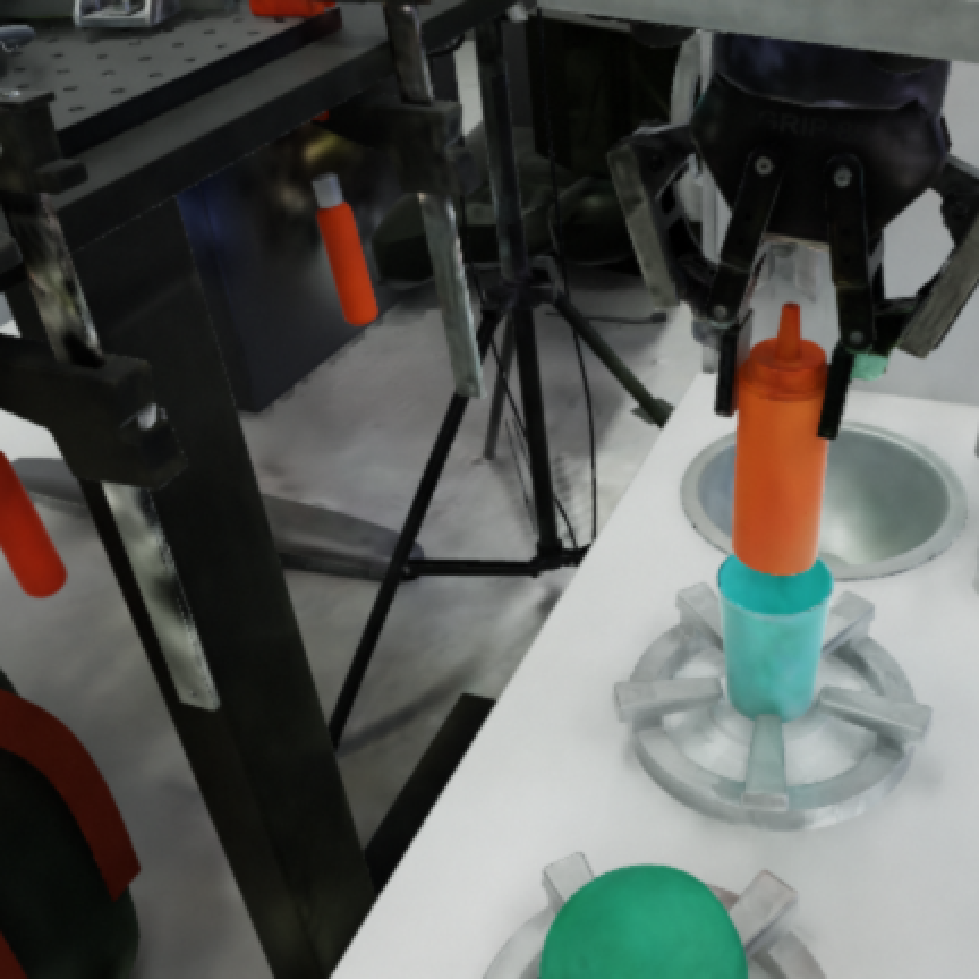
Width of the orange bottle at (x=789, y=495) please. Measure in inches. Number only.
1.4
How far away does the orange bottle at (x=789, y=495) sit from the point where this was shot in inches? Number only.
17.0
